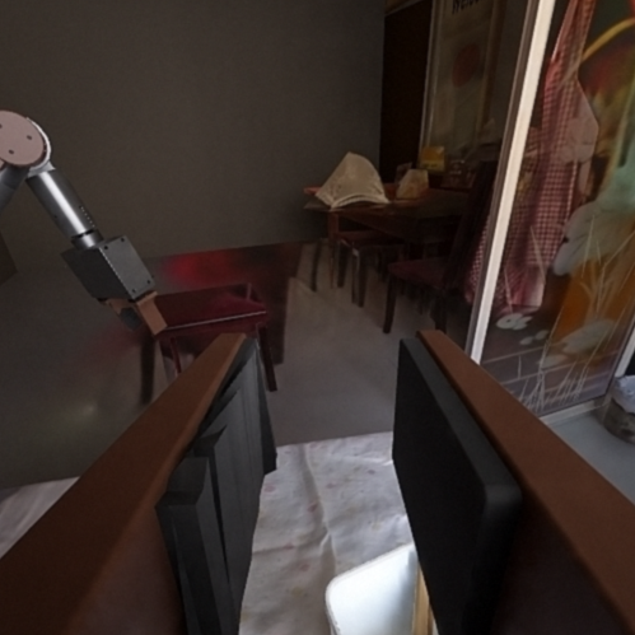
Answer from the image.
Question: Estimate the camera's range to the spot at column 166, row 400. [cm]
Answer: ~4 cm.

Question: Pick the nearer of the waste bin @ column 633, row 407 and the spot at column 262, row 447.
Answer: The spot at column 262, row 447.

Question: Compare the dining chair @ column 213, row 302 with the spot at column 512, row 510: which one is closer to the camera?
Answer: The spot at column 512, row 510.

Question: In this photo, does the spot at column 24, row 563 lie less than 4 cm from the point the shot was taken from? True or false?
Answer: True.

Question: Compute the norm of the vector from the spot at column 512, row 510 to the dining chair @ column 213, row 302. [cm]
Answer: ~180 cm.

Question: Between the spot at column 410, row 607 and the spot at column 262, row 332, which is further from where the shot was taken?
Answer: The spot at column 262, row 332.

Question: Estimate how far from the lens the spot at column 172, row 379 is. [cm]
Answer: ~161 cm.

